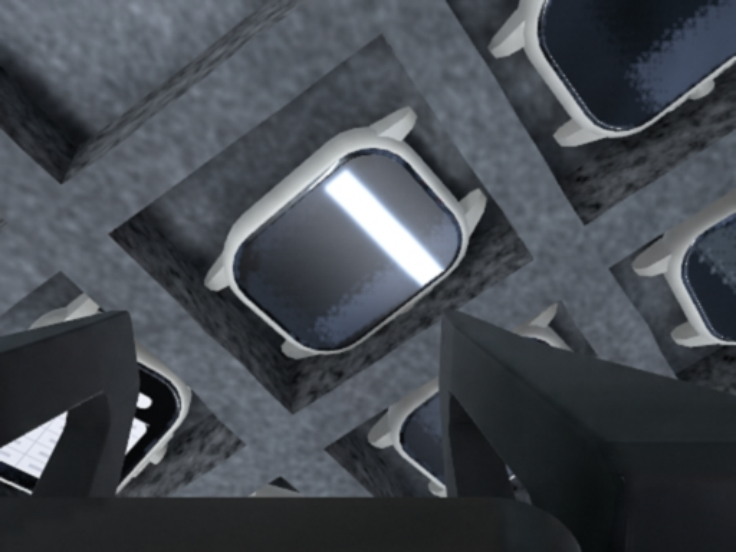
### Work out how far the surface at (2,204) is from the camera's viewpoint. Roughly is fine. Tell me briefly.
Depth: 0.15 m.

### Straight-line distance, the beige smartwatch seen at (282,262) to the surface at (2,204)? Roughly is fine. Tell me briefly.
Roughly 0.05 m.

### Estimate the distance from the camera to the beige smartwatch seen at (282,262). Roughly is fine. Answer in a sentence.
That's 0.17 m.

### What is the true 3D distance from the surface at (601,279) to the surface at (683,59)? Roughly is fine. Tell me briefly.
Around 0.05 m.

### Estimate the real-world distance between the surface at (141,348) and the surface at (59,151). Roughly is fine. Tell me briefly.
0.05 m or so.

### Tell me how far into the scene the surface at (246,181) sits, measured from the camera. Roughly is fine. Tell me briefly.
Estimated at 0.17 m.

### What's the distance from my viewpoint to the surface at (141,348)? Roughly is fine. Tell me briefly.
0.18 m.

